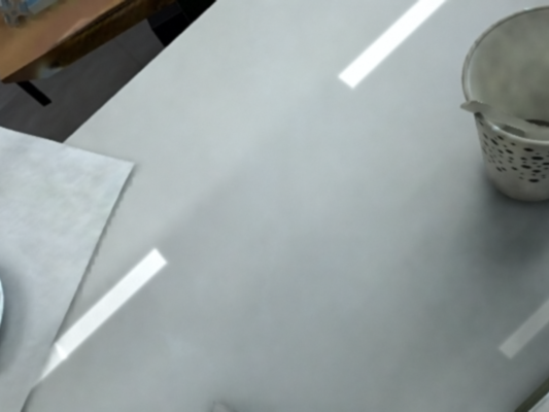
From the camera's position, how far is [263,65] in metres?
0.53

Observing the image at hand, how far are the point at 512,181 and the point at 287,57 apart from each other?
227 millimetres

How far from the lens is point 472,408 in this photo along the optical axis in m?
0.38

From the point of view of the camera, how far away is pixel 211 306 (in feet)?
1.49

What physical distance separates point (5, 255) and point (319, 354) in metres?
0.30

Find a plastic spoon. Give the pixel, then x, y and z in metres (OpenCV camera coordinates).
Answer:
[495,115], at (0.126, -0.051, 0.342)

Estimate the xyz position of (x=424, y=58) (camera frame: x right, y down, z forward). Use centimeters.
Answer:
(12.1, -11.9, 48.3)

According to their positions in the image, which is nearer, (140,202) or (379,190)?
(379,190)

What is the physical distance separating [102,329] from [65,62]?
19.97 inches

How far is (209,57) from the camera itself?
0.55 meters

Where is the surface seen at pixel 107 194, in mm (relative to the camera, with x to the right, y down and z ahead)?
(-147, -10, 519)

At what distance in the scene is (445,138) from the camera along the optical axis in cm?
45.2

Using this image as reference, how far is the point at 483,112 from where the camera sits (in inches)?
13.06

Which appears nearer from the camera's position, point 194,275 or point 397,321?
point 397,321

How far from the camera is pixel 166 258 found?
48.2 cm

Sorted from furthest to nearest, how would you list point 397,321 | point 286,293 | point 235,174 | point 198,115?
1. point 198,115
2. point 235,174
3. point 286,293
4. point 397,321

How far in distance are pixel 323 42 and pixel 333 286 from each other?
0.22 m

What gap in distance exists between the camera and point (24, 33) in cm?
84.3
